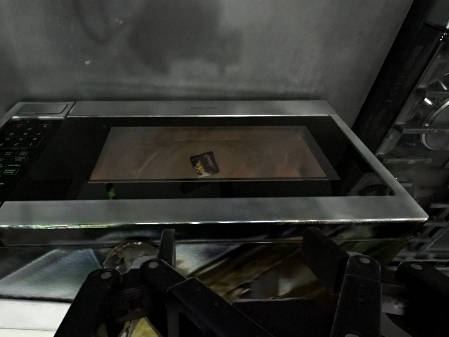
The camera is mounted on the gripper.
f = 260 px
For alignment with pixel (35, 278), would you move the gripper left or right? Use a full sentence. Horizontally, pixel (35, 278) is offset from the gripper to the left.
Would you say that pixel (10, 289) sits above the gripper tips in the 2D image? Nope.
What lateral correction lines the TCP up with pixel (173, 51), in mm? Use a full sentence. To be in line with pixel (173, 51), the fingertips should slide 49 mm to the left.
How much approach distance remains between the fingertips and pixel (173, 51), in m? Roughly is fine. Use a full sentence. The forward distance from the fingertips along the tool axis to pixel (173, 51) is 0.34 m.
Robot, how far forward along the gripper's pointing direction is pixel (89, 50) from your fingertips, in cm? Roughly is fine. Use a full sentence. The forward distance from the fingertips along the tool axis to pixel (89, 50) is 34 cm.
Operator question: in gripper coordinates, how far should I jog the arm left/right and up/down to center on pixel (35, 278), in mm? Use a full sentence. To center pixel (35, 278) on the tool axis, the gripper moves 216 mm to the left and 115 mm down.
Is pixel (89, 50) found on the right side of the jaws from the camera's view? Nope
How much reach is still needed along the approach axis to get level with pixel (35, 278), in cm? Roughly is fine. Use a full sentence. The forward offset of pixel (35, 278) from the gripper's fingertips along the gripper's axis is 13 cm.
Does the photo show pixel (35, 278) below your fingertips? Yep.
